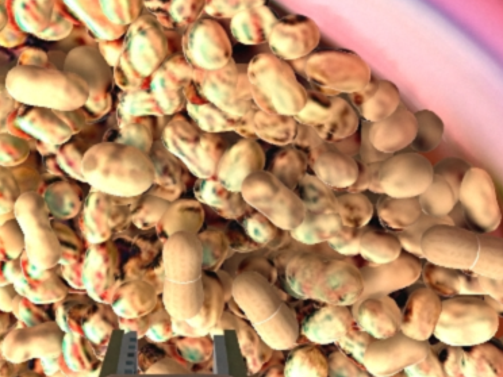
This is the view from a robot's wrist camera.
How wide does the tan peanut pod located at 177,266 measure, in inches? Answer in JSON. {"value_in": 0.5}
i need the depth for the tan peanut pod located at 177,266
Use inches. Answer in JSON. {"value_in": 8.6}
How far does the loose peanut located at 66,95 lie from the point of view of this shot, in inches? Answer in JSON. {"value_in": 8.3}
